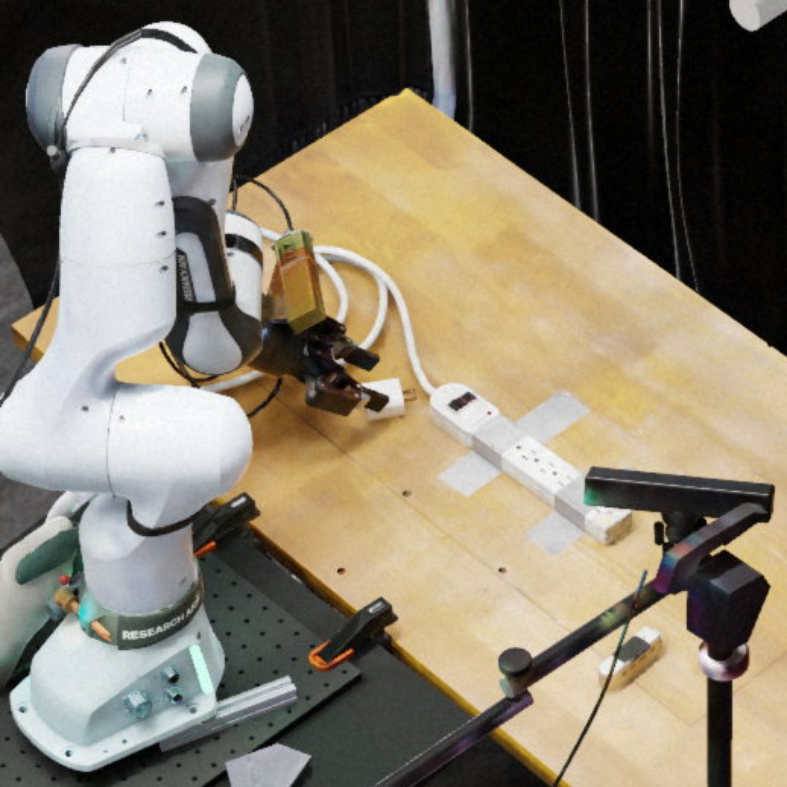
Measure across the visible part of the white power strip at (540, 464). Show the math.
True span ~ 4.9 cm
Edge pixels: (524, 487), (551, 451)
Span in the image = sqrt((551 - 524)**2 + (487 - 451)**2) = 45 px
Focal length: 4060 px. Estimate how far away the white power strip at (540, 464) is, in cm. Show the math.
Depth = focal length * true span / span in the image = 4060 * 4.9 / 45 = 442.1 cm
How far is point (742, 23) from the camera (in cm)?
310.2
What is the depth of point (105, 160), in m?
3.820
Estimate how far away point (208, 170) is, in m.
4.065
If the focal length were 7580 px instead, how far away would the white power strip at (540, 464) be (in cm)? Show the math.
Depth = focal length * true span / span in the image = 7580 * 4.9 / 45 = 825.4 cm
